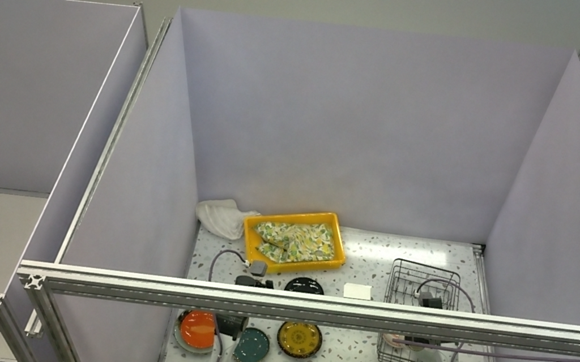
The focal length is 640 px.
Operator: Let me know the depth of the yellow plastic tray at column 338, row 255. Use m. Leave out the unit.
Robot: 2.48
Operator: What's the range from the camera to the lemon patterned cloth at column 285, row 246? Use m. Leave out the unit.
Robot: 2.47
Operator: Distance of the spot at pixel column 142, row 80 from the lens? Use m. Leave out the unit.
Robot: 1.79
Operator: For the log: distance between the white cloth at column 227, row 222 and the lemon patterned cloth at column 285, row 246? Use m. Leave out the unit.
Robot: 0.26
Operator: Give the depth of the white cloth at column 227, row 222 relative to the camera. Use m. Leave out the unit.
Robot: 2.56
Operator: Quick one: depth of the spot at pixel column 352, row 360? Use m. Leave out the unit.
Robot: 2.21
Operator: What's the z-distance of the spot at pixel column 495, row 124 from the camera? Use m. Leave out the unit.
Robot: 2.13
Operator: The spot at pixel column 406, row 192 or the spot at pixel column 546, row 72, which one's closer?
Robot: spot at pixel column 546, row 72
